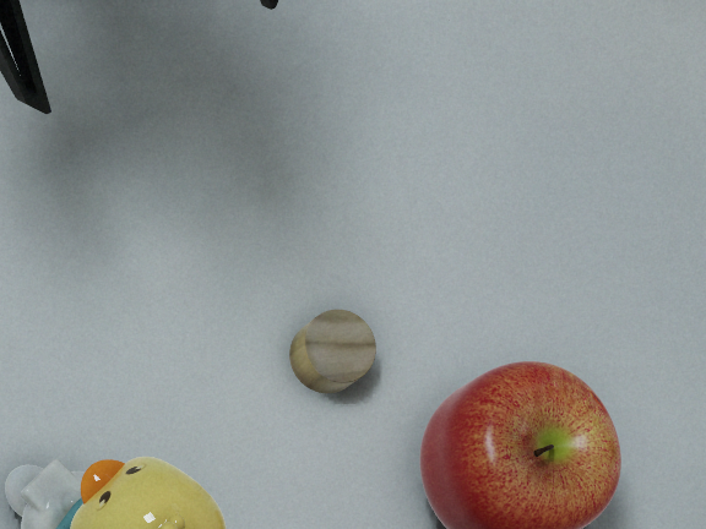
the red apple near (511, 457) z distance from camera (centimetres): 117
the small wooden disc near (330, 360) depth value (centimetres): 121
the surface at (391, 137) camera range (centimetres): 127
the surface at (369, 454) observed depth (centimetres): 123
